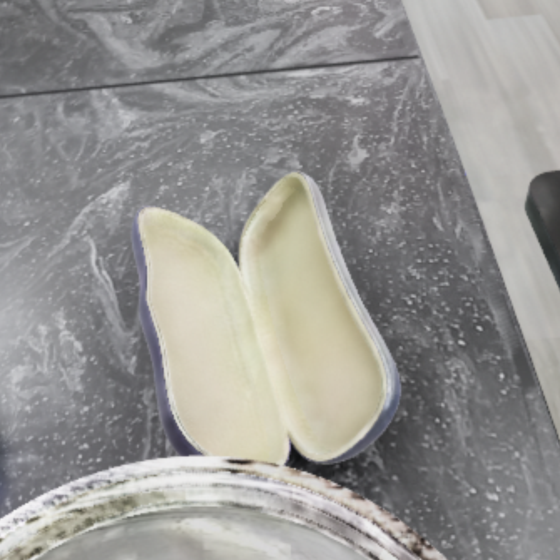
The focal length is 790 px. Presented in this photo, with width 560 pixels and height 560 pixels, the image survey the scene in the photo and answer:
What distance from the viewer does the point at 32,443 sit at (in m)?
0.36

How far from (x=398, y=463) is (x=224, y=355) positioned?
0.309 ft

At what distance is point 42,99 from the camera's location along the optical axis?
21.58 inches

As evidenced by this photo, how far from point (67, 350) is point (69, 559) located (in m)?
0.17

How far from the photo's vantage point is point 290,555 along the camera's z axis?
25.2 cm

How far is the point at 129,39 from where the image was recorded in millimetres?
595

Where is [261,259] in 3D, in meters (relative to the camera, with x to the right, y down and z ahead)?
(-0.010, -0.011, 0.424)

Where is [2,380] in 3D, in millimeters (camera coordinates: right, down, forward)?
(-136, 49, 386)

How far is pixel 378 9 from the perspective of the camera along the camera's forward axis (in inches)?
23.67

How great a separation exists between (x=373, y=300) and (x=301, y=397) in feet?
0.23

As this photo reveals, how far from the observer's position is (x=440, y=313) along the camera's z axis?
1.307ft

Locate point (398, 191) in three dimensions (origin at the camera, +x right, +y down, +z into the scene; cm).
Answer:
(6.8, -5.1, 46.1)

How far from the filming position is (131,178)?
484 millimetres

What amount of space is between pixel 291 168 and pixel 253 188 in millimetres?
28

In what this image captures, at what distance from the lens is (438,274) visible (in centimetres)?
41.6

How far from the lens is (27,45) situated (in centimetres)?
59.8

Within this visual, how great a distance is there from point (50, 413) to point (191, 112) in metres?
0.24

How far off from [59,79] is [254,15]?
0.16m
